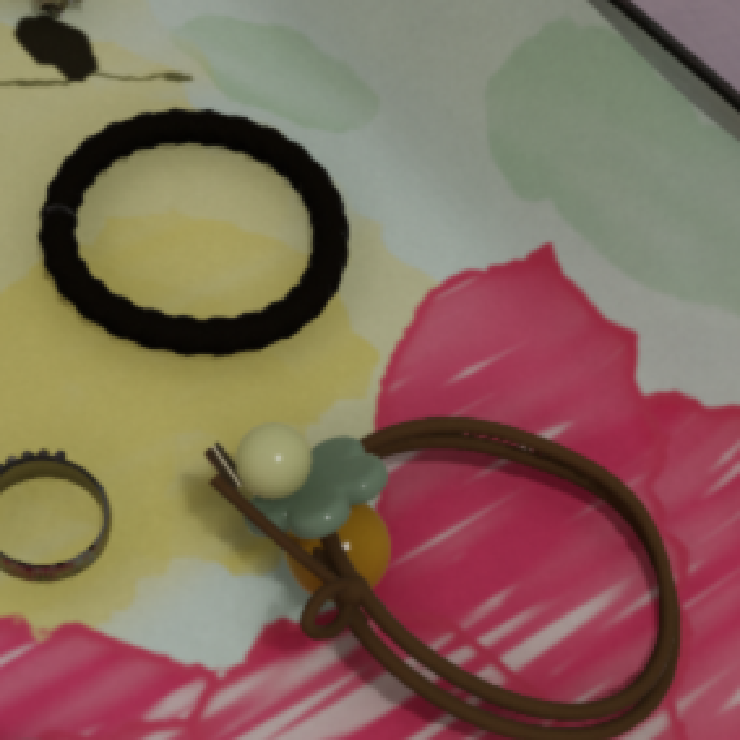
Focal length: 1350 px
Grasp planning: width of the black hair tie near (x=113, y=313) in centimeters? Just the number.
5.5
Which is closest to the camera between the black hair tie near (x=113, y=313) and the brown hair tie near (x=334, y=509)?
brown hair tie
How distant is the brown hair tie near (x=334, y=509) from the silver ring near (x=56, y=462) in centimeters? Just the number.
4.8
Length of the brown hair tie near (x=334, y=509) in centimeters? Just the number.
7.7
